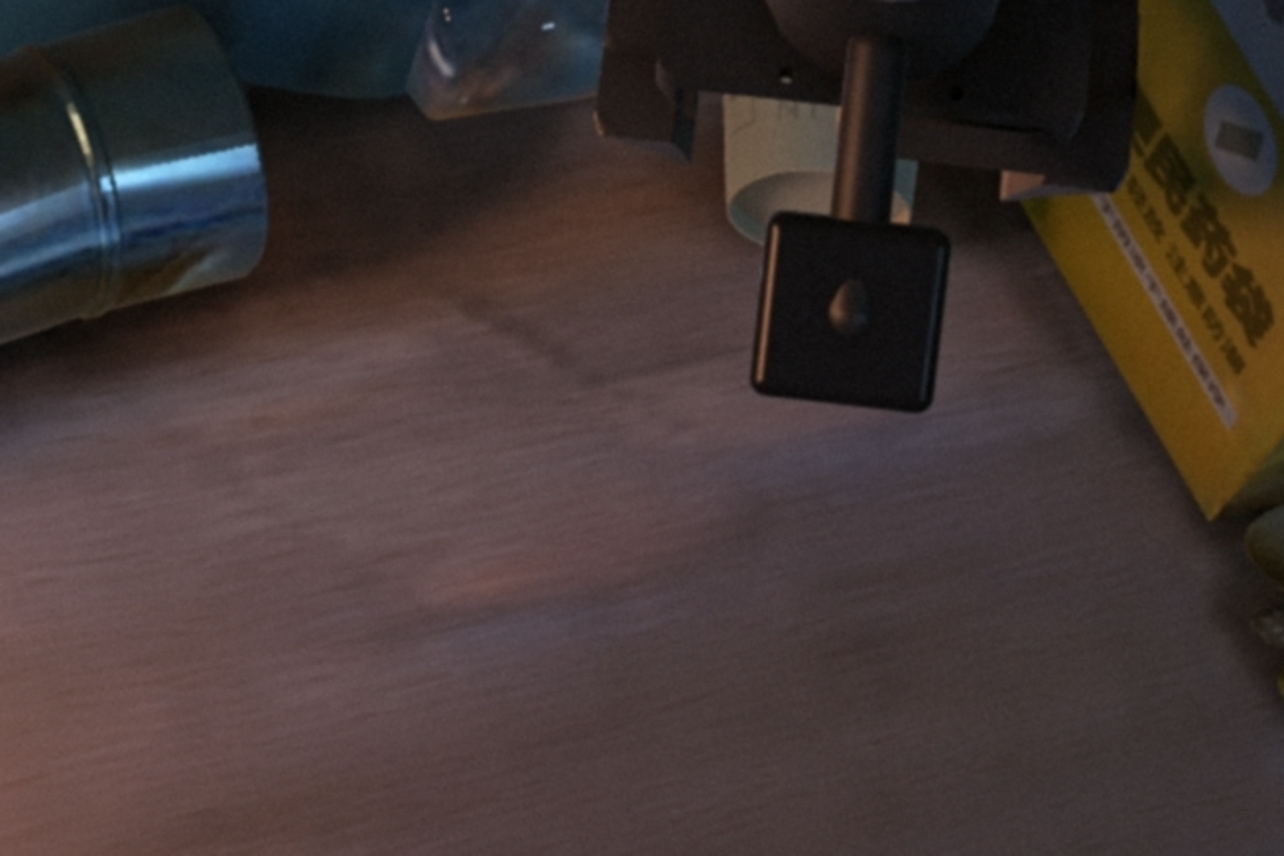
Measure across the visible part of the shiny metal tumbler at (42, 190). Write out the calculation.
Real size ≈ 7.3 cm
Opposite edges: (2, 57), (81, 318)
Apparent size = √((81 - 2)² + (318 - 57)²) = 273 px
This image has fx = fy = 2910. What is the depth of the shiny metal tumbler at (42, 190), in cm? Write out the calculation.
Distance from the camera = focal length × real size / apparent size = 2910 × 7.3 / 273 = 77.8 cm
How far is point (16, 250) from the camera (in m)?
0.753
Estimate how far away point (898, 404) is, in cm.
65.6
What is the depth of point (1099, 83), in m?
0.714
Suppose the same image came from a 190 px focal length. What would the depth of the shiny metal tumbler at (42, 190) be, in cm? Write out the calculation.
Distance from the camera = focal length × real size / apparent size = 190 × 7.3 / 273 = 5.1 cm
